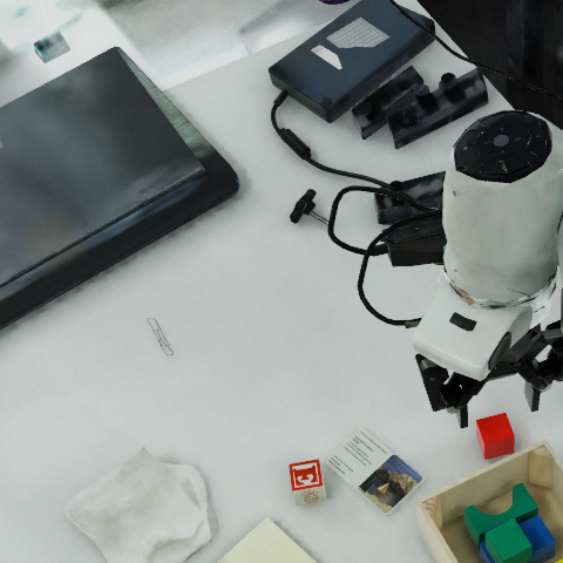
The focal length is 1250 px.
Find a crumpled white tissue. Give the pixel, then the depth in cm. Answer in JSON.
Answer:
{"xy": [144, 511], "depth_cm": 118.4}

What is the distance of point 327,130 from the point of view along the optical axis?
4.870 feet

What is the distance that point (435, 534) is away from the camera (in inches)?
42.23

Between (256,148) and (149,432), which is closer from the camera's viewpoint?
(149,432)

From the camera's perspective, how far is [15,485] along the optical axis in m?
1.24

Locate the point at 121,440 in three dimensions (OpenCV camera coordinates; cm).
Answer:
(-16.0, 15.9, 125.2)

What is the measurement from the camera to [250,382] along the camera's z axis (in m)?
1.27

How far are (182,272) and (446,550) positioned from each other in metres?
0.47

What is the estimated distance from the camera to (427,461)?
1188 mm

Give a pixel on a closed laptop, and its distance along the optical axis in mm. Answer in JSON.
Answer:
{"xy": [81, 148], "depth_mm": 1479}

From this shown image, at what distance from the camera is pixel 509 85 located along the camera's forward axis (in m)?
2.39

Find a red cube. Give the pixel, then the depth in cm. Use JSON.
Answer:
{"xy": [490, 438], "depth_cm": 115.9}

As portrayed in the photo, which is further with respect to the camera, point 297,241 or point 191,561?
point 297,241

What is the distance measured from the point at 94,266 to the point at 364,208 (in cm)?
30.7

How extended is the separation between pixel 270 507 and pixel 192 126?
1.666 ft

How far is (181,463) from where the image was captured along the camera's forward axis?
1.23 meters

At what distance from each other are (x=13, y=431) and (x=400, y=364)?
40.0 centimetres

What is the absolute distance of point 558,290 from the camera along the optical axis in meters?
1.29

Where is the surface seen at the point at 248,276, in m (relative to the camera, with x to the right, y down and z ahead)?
(-0.036, -0.006, 1.362)

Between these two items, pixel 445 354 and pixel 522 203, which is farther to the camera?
pixel 445 354
